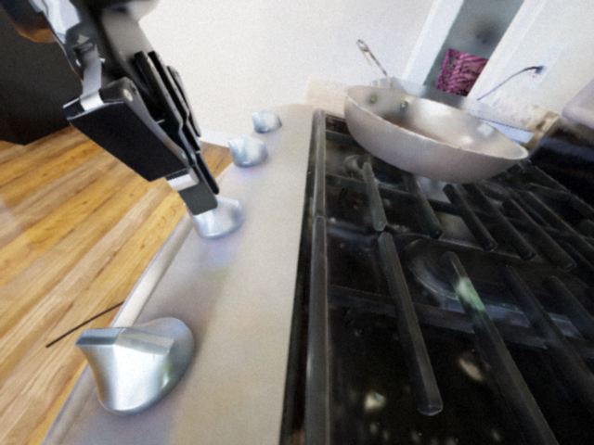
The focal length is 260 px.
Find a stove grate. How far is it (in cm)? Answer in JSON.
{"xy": [560, 227], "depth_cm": 33.3}
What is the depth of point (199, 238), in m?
0.22
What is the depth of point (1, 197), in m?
1.34
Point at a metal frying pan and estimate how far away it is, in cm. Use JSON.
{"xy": [400, 143], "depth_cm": 30.1}
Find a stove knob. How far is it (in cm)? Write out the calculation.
Location: (225, 212)
Edges: (193, 222), (244, 210)
Apparent size = sqrt((244 - 193)**2 + (222 - 210)**2) = 52 px
Physical size ~ 4.4 cm
Distance = focal length * physical size / apparent size = 260 * 4.4 / 52 = 22.0 cm
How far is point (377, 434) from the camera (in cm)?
15.3
